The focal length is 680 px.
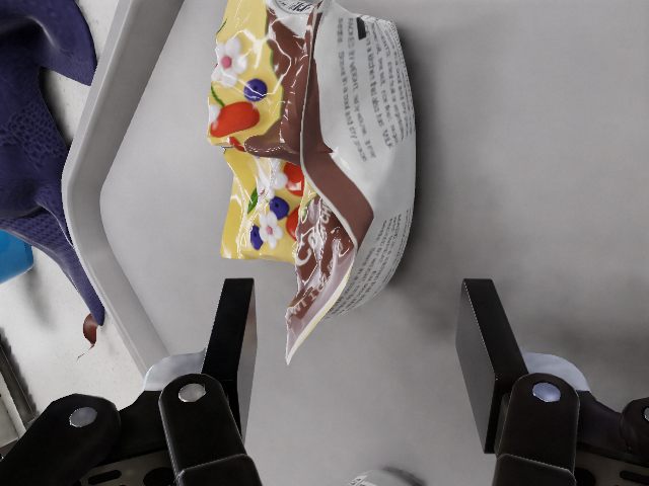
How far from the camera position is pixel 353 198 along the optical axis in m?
0.185

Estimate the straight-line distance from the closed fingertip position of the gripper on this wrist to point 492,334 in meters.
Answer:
0.040

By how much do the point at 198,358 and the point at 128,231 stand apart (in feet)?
0.961

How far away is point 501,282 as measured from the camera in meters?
0.218

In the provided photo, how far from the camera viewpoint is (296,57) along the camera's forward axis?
0.228 metres

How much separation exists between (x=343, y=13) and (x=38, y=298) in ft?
1.768

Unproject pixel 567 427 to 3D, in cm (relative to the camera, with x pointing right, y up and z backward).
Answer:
(4.2, -3.2, -11.7)

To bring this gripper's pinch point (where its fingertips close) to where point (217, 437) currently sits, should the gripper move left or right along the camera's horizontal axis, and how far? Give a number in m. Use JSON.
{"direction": "left", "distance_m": 0.026}

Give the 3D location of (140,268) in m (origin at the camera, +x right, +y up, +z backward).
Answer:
(-0.114, -0.016, -0.423)

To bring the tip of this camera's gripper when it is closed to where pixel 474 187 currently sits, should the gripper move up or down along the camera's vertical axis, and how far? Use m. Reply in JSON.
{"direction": "up", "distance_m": 0.033}

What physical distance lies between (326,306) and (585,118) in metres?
0.087

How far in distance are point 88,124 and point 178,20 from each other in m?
0.098

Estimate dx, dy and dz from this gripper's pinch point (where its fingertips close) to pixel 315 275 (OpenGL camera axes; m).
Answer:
(-0.011, 0.005, -0.042)

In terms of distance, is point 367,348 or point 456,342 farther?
point 367,348

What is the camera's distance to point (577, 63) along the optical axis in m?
0.175

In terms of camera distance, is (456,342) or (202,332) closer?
(456,342)

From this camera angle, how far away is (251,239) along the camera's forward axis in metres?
0.264

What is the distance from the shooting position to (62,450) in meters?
0.113

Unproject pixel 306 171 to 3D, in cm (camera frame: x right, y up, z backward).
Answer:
(-0.5, 1.9, -18.5)

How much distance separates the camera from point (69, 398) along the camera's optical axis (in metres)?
0.123

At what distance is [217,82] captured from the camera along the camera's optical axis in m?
0.241

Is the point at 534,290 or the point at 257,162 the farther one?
the point at 257,162

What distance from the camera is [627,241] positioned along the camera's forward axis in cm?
18.2

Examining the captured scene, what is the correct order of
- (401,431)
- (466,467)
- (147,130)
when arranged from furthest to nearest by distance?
(147,130) → (401,431) → (466,467)

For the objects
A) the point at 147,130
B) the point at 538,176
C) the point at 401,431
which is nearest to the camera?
the point at 538,176

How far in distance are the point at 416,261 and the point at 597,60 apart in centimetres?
9.6

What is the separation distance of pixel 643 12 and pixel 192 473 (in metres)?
0.141
